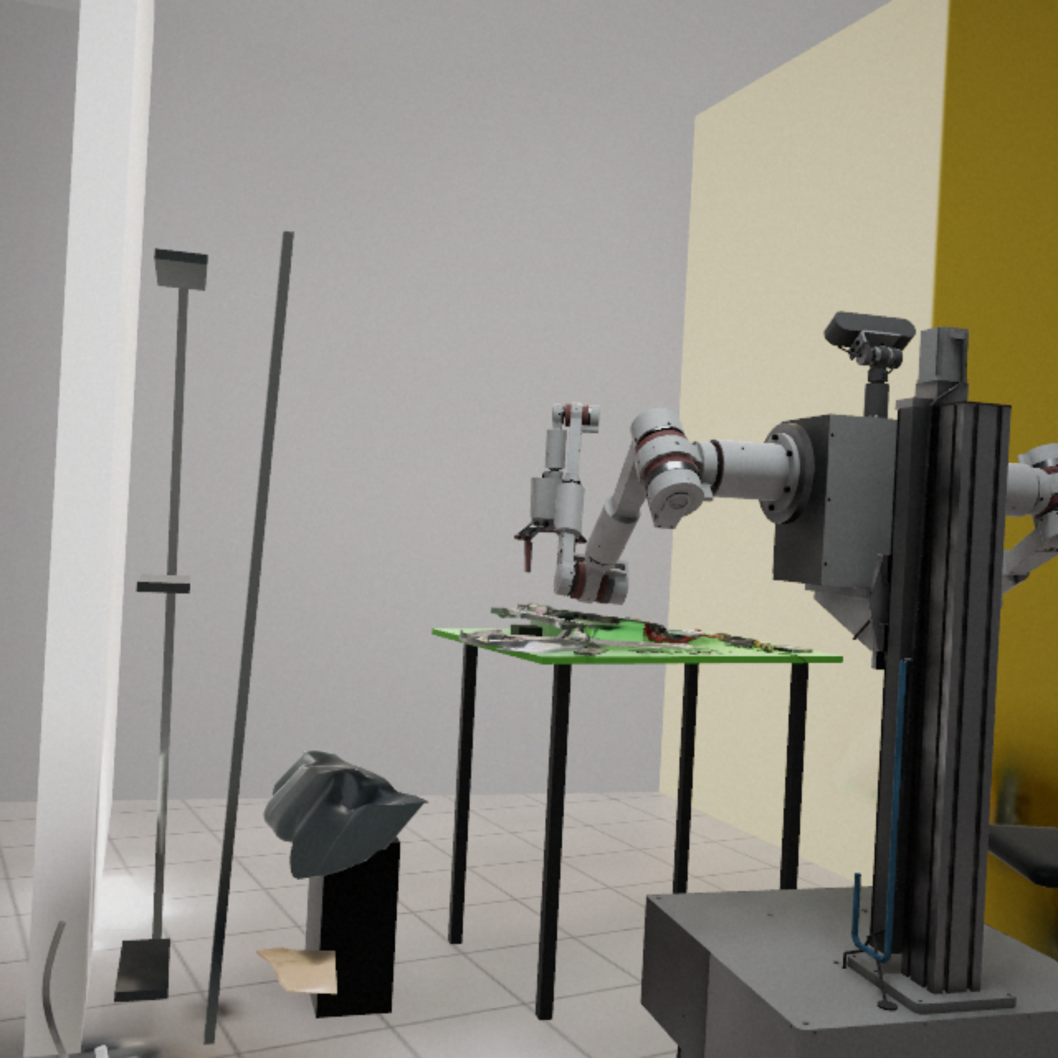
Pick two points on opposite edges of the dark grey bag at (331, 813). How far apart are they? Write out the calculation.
True span ≈ 25.7 cm
Edges: (289, 860), (370, 772)
Span in pixels = √((370 − 289)² + (860 − 772)²) = 120 px
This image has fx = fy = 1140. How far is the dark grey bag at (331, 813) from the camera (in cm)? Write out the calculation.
Distance from the camera = focal length × true span / span in pixels = 1140 × 25.7 / 120 = 244.2 cm
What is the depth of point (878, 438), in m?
1.829
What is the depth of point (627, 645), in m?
2.603
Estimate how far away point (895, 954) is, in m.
1.785
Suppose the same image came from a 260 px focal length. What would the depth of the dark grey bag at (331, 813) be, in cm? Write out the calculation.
Distance from the camera = focal length × true span / span in pixels = 260 × 25.7 / 120 = 55.7 cm
